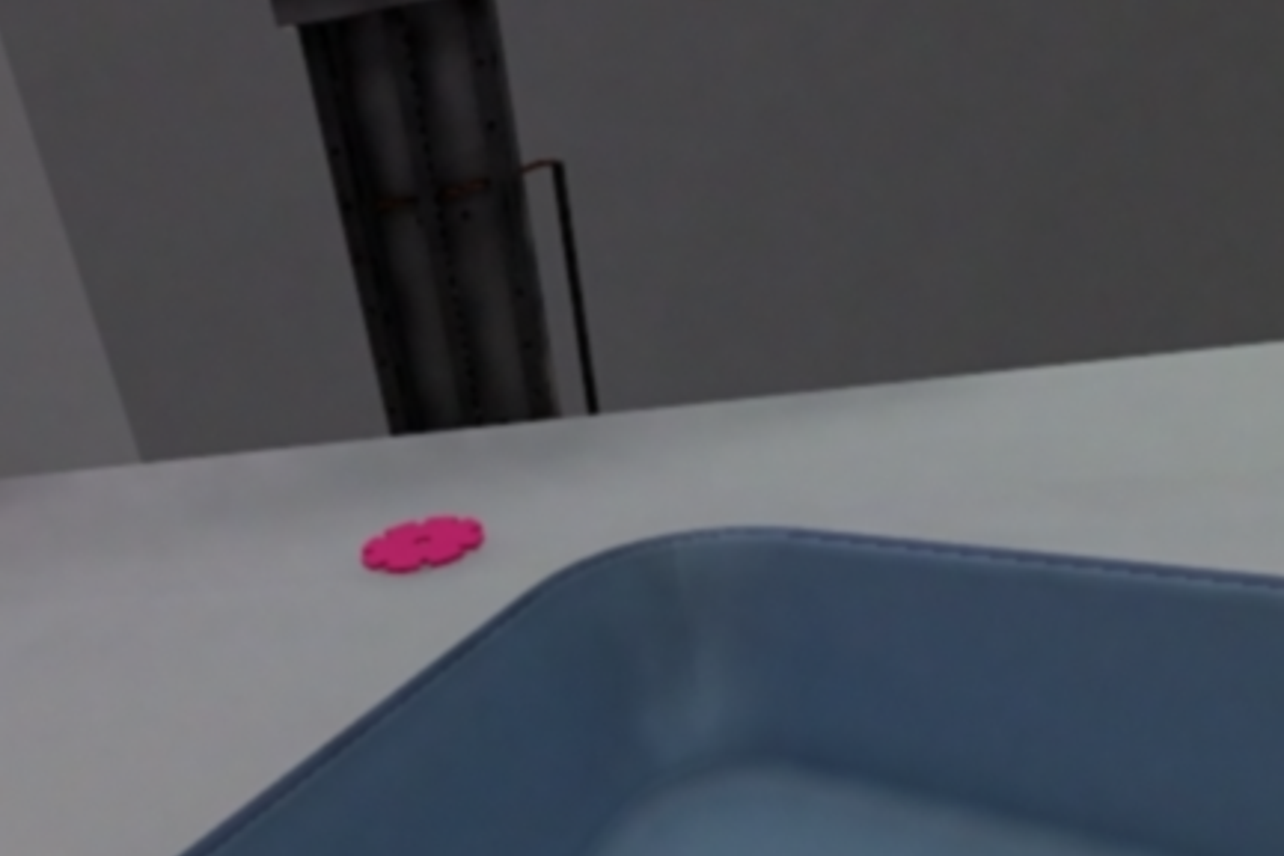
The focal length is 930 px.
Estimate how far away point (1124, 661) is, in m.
0.112
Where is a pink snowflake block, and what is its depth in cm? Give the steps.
Pixel: (435, 554)
Edge pixels: (360, 557), (484, 532)
Size in the image = √((484 − 360)² + (557 − 532)²) = 126 px
Real size ≈ 3.3 cm
Depth = focal length × real size ÷ size in the image = 930 × 3.3 ÷ 126 = 24.4 cm
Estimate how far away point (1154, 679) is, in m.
0.111
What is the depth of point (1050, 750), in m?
0.118
